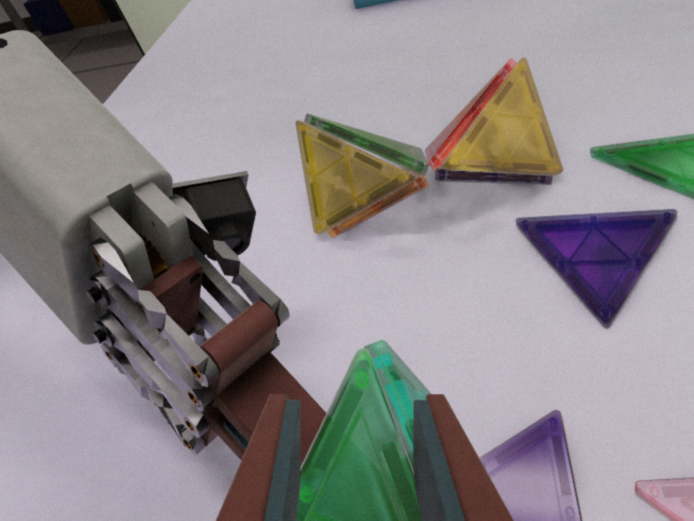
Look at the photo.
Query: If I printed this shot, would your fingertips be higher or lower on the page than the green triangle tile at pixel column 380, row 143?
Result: lower
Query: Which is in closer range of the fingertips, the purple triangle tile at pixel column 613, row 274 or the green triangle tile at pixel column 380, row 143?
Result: the purple triangle tile
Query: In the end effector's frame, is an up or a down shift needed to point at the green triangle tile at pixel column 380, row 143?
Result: up
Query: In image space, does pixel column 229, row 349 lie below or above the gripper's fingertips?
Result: above
